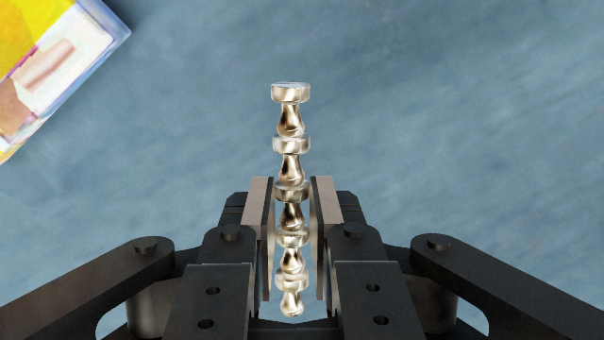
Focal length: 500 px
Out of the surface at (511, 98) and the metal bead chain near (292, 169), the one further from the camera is the surface at (511, 98).
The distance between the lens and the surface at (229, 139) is 23.3 cm.
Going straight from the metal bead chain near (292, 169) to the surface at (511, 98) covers 13.0 cm.
